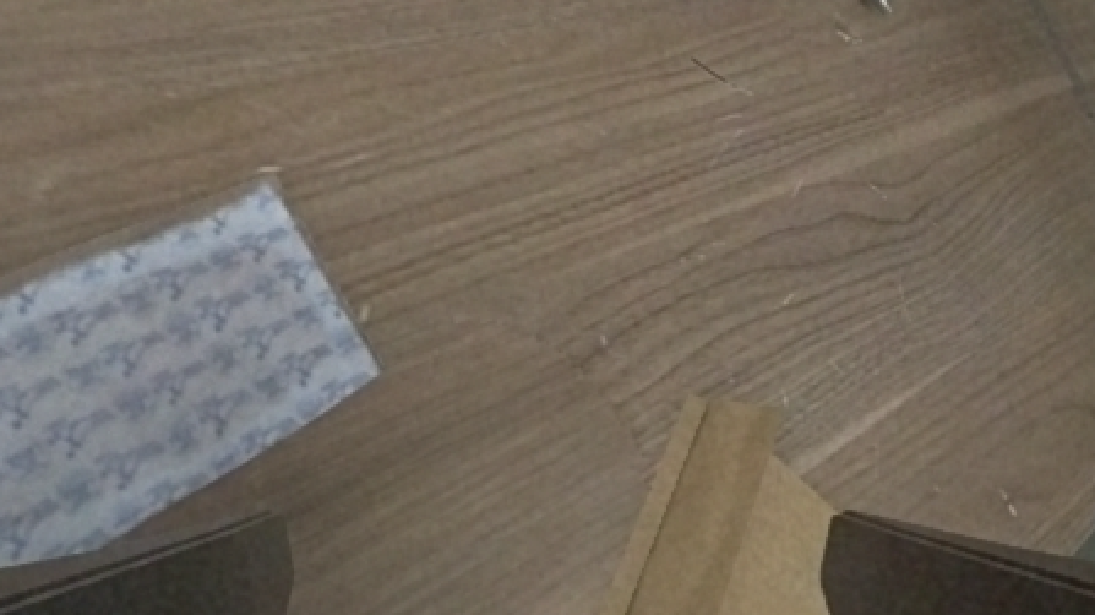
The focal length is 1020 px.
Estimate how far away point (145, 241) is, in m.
0.280
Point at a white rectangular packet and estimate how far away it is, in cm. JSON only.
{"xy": [62, 393], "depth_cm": 25.3}
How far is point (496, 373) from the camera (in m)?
0.334
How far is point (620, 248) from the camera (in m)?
0.388
